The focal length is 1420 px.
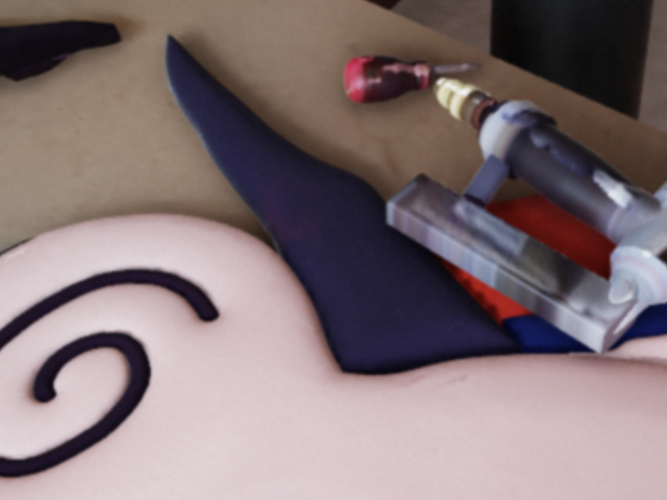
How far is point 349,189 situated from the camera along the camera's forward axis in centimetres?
92.1

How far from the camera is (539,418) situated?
78.5 centimetres

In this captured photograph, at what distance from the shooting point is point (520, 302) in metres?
0.834

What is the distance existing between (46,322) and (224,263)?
4.50 inches

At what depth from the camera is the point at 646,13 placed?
4.474 ft

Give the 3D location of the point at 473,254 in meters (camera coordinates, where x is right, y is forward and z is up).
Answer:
(0.083, 0.841, -0.002)

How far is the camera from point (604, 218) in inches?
33.62

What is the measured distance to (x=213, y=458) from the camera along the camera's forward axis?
779 millimetres

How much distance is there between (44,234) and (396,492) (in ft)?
1.007

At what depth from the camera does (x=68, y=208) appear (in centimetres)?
96.4

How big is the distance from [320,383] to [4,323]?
205 millimetres

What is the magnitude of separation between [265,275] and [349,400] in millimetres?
113

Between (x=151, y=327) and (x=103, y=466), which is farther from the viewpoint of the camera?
(x=151, y=327)

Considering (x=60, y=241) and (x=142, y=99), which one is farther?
(x=142, y=99)

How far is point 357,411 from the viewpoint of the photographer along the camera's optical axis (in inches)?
31.33

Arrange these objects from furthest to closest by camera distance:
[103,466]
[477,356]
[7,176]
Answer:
[7,176]
[477,356]
[103,466]

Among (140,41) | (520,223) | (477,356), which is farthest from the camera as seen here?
(140,41)

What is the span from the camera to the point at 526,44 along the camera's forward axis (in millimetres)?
1369

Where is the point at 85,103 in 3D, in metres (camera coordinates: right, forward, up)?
(-0.182, 1.039, 0.107)

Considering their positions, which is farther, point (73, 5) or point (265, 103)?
point (73, 5)

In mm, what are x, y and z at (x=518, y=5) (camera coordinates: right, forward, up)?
(175, 1345, 232)

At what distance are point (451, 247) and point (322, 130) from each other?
191 mm

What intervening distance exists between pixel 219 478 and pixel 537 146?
28.9 cm
